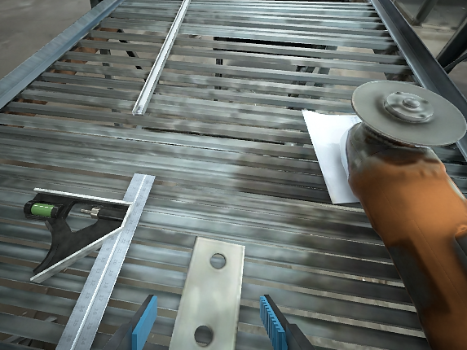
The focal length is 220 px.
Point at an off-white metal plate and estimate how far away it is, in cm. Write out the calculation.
Pixel: (202, 290)
Edges: (180, 302), (238, 314)
Size in the image = √((238 - 180)² + (314 - 302)²) = 59 px
True size ≈ 4.9 cm
Depth = focal length · true size / size in the image = 220 · 4.9 / 59 = 18.3 cm
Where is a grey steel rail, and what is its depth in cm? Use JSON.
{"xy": [22, 79], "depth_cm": 37.7}
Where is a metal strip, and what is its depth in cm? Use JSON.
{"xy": [180, 15], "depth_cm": 53.6}
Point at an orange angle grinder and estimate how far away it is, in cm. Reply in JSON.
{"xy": [430, 222], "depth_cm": 16.6}
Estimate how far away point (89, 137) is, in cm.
30.1
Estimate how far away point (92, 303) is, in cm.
18.0
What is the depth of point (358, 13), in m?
0.550
